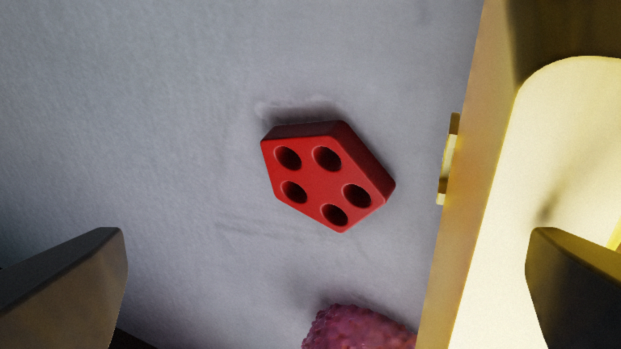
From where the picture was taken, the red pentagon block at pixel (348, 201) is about twenty-eight centimetres away.
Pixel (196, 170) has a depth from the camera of thirty-three centimetres.
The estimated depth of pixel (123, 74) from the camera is thirty-one centimetres.
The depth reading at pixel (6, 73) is thirty-six centimetres.
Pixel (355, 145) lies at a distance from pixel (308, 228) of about seven centimetres.
